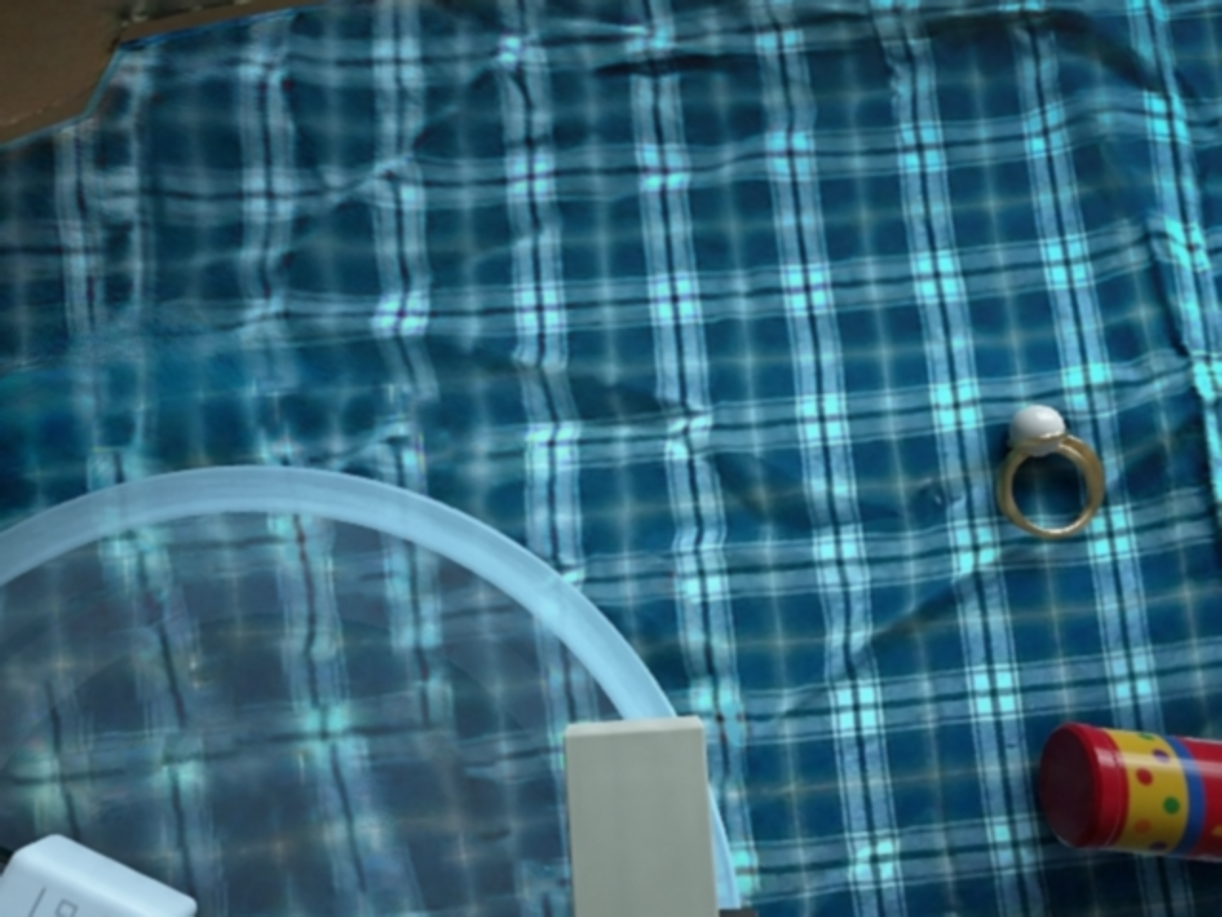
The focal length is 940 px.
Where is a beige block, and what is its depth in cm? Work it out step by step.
Location: (640, 841)
Edges: (567, 825), (711, 815)
Apparent size = √((711 − 567)² + (825 − 815)²) = 144 px
Actual size ≈ 2.8 cm
Distance from the camera = focal length × actual size ÷ apparent size = 940 × 2.8 ÷ 144 = 18.3 cm
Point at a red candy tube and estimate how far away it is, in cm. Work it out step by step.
Location: (1138, 780)
Edges: (1126, 851), (1137, 731)
Apparent size = √((1137 − 1126)² + (851 − 731)²) = 121 px
Actual size ≈ 2.9 cm
Distance from the camera = focal length × actual size ÷ apparent size = 940 × 2.9 ÷ 121 = 22.5 cm
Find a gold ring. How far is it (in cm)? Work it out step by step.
Location: (1028, 426)
Edges: (1038, 536), (1065, 427)
Apparent size = √((1065 − 1038)² + (536 − 427)²) = 112 px
Actual size ≈ 3.0 cm
Distance from the camera = focal length × actual size ÷ apparent size = 940 × 3.0 ÷ 112 = 25.2 cm
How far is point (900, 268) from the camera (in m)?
0.27
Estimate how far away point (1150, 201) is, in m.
0.27
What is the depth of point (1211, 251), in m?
0.27
